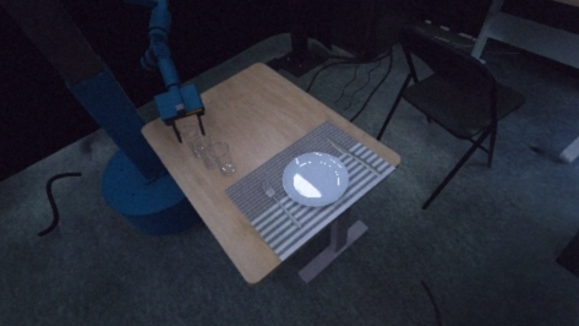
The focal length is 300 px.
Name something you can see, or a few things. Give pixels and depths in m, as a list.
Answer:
- gray striped placemat (261, 210): 0.887 m
- white round plate (310, 181): 0.921 m
- folding chair (481, 99): 1.304 m
- clear glass tumbler (202, 152): 0.923 m
- silver metal fork (295, 222): 0.847 m
- silver metal knife (355, 157): 0.966 m

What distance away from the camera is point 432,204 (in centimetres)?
150.2

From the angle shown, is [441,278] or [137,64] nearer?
[441,278]

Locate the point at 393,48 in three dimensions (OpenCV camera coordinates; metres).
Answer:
(0.805, -0.887, 2.337)

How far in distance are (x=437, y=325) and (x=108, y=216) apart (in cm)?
171.7

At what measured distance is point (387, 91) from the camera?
2.045 meters

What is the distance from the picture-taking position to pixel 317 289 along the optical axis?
4.273 feet

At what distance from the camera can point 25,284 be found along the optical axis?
1443 millimetres

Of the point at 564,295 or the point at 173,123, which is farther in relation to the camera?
the point at 564,295

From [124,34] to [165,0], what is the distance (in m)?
0.658

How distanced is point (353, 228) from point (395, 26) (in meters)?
1.585

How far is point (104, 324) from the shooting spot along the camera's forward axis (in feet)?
4.250

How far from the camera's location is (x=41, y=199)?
1771mm

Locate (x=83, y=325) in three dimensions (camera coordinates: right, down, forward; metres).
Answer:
(-0.932, 0.735, 1.300)

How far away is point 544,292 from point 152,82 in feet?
7.304

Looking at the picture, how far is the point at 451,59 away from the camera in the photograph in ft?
3.252

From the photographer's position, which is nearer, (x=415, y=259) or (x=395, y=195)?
(x=415, y=259)

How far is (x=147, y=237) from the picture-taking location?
154.2 cm
